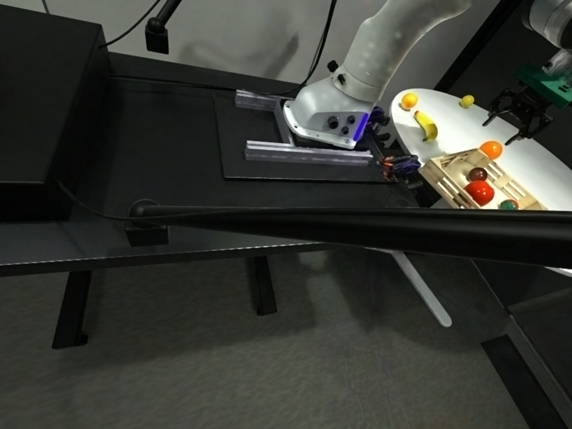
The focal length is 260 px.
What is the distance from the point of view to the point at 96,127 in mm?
530

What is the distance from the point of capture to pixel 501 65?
1.563m

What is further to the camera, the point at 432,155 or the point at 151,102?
the point at 432,155

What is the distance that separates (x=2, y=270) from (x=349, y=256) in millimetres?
1349

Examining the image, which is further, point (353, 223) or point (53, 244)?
point (53, 244)

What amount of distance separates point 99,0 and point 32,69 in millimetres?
958

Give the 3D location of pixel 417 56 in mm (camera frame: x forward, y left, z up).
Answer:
(1621, -841, 999)

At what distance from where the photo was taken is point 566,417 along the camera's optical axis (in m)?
1.273

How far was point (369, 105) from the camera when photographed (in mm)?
584

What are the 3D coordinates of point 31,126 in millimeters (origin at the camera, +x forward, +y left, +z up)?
(384, 377, 130)

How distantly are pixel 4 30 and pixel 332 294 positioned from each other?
1340 mm

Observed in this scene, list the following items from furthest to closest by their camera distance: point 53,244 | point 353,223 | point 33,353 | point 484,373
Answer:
point 484,373, point 33,353, point 53,244, point 353,223

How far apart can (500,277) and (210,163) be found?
6.194 feet

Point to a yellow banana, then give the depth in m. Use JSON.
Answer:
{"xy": [423, 120], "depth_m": 0.968}

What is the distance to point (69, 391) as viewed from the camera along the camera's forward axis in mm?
823

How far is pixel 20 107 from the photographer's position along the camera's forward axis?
0.398m

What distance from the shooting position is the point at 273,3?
4.006ft

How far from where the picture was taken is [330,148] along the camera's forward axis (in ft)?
2.070
